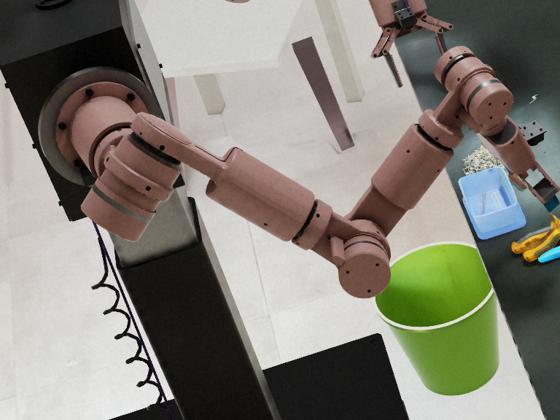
| depth at the orange pliers at pixel (547, 238) | 252 cm. |
| farther from camera (point (370, 283) vs the blue tub at pixel (499, 179)) | The blue tub at pixel (499, 179). |
| dist point (370, 283) to the orange pliers at pixel (547, 238) | 47 cm. |
